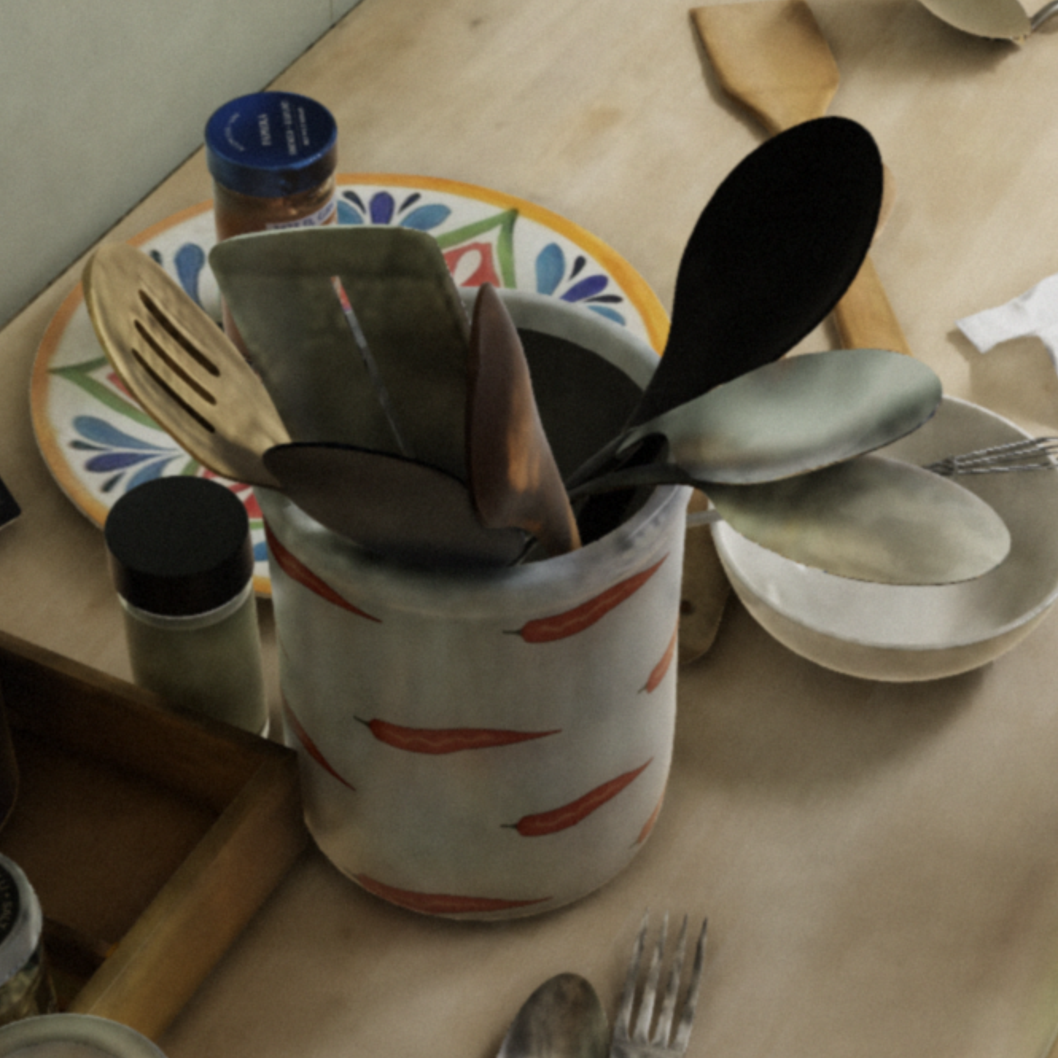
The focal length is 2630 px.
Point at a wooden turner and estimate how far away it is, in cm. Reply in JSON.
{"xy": [762, 80], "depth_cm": 128.3}
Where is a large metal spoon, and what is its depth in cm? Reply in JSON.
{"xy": [815, 395], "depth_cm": 79.7}
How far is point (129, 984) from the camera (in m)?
0.841
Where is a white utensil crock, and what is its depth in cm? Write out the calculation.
Location: (392, 692)
Endpoints: (282, 702), (676, 702)
Apparent size = 676 - 282 = 394 px
Actual size ≈ 13.3 cm
Depth = focal length × actual size / apparent size = 2630 × 13.3 / 394 = 88.8 cm
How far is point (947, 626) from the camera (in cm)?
102.9
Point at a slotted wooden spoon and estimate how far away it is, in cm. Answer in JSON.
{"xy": [199, 387], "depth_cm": 79.3}
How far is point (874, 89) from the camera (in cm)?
129.7
